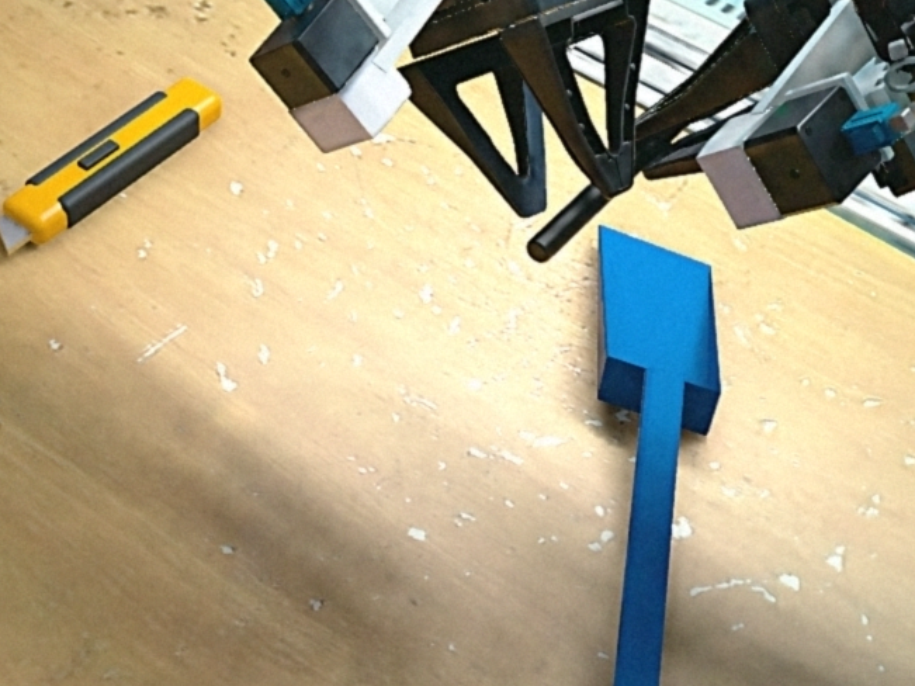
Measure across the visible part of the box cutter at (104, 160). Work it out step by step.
Physical size ≈ 3.4 cm
Opposite edges: (88, 137), (123, 189)
Size in the image = sqrt((123 - 88)^2 + (189 - 137)^2) = 63 px
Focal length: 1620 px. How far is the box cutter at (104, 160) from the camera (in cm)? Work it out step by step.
Distance = focal length * physical size / size in the image = 1620 * 3.4 / 63 = 87.4 cm
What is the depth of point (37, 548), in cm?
69.8
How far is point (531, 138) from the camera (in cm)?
65.1
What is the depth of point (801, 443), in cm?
75.5
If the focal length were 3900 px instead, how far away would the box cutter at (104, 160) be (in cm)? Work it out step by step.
Distance = focal length * physical size / size in the image = 3900 * 3.4 / 63 = 210.5 cm
